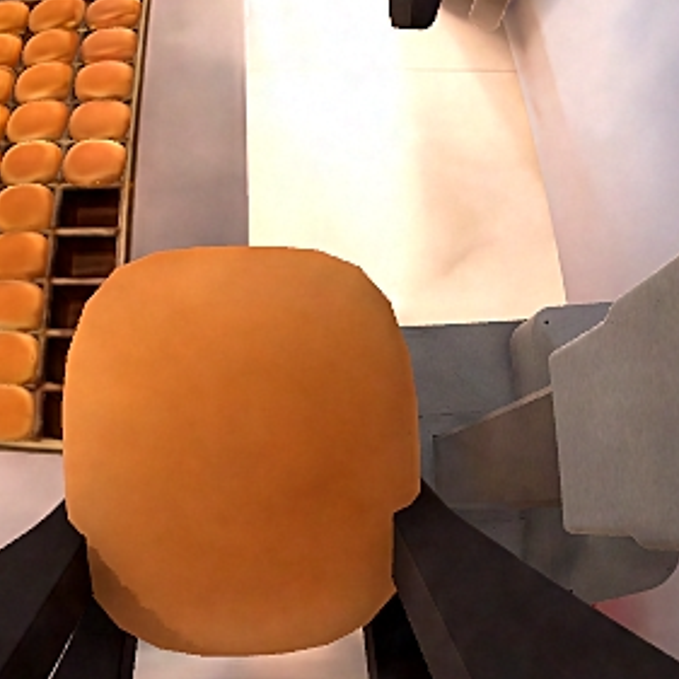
the point at [114, 315] camera range ... 7.9 cm.
deeper object, the golden loaf located at [303, 380] vs the point at [542, 436] ... The point at [542, 436].
the point at [141, 274] depth ... 8.1 cm.
the point at [32, 180] distance from viewpoint ... 56.0 cm.
depth of the point at [356, 358] ... 8.0 cm.
